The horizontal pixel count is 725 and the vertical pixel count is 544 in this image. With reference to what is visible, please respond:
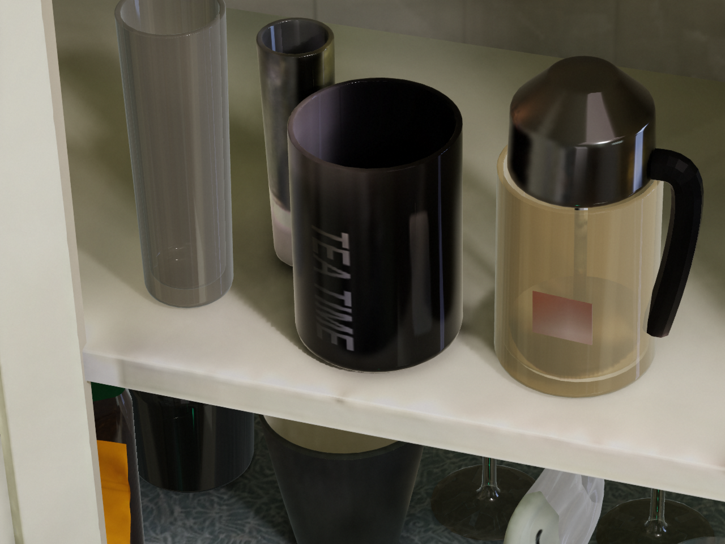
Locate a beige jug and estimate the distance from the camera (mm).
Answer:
[567,281], 1144 mm

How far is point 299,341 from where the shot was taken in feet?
4.018

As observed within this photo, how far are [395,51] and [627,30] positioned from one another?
126mm

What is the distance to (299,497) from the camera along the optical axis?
1.483 m

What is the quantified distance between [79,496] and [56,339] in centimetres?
9.2

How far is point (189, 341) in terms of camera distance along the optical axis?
1227mm

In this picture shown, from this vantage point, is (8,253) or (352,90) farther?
(352,90)

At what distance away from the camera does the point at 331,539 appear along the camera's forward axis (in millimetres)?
1500

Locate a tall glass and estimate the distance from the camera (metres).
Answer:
(173, 101), 1.173 metres

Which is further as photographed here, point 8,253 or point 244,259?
point 244,259

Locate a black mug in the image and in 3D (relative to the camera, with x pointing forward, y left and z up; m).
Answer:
(396, 257), at (1.164, -0.015, 0.006)

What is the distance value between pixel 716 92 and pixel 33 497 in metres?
0.433

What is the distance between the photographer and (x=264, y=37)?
3.988 ft

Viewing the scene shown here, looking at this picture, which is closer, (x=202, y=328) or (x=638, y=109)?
(x=638, y=109)

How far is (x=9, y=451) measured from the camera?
117.7cm

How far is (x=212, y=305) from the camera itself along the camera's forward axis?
1249mm

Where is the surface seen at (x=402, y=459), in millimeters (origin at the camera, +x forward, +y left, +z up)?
(1465, -22, -103)

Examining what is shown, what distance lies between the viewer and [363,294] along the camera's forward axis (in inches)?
46.26

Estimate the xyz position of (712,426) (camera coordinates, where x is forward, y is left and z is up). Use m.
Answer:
(1.167, -0.153, -0.068)

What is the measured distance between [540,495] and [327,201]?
0.206 metres

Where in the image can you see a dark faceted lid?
(561,126)
